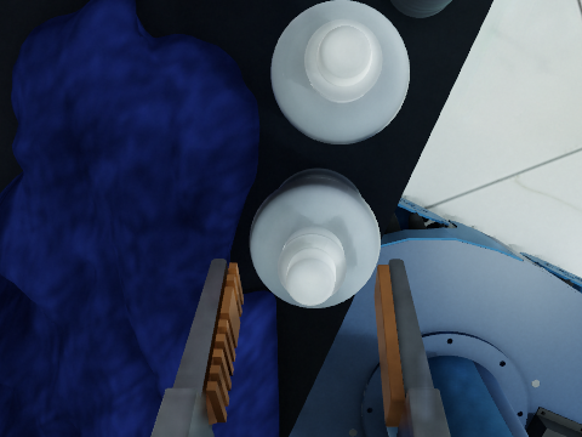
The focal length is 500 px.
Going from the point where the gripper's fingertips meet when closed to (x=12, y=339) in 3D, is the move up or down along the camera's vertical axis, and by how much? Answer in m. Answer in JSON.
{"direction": "down", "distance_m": 0.035}

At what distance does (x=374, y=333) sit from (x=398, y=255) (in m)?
0.12

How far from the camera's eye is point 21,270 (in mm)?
210

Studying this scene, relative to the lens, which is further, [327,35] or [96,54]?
[96,54]

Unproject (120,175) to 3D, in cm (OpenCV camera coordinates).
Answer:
(-6.7, -1.7, 20.1)

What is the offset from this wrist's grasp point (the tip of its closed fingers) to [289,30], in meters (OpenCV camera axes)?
(-0.005, -0.074, 0.012)

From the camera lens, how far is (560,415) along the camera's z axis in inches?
28.87

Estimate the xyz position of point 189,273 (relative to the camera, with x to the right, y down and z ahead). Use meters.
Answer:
(-0.044, 0.024, 0.220)

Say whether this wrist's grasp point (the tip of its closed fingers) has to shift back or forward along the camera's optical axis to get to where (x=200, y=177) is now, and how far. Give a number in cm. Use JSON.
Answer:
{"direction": "forward", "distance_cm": 6.7}

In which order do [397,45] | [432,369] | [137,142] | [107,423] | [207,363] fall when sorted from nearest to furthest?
[207,363] → [397,45] → [137,142] → [107,423] → [432,369]

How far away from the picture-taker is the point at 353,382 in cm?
75.0

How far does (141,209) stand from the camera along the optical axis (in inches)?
8.04

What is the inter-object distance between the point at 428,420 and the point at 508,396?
0.73 m

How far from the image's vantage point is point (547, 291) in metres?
0.70

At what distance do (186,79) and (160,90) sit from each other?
11 mm

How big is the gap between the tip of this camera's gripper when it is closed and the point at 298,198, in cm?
3.2

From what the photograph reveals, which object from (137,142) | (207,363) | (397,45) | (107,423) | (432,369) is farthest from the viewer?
(432,369)

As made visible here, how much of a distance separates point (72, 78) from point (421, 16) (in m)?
0.15

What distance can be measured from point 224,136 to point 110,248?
66mm

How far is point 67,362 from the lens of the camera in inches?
8.55

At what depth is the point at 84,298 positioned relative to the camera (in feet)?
0.71

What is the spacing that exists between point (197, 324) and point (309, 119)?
7.0cm

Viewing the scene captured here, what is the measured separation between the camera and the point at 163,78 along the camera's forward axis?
8.14 inches

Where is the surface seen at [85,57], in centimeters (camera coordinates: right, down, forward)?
(-8.2, -6.4, 20.5)

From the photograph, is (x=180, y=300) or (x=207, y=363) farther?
(x=180, y=300)

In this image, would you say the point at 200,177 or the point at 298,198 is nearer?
the point at 298,198

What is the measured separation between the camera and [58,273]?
0.697 feet
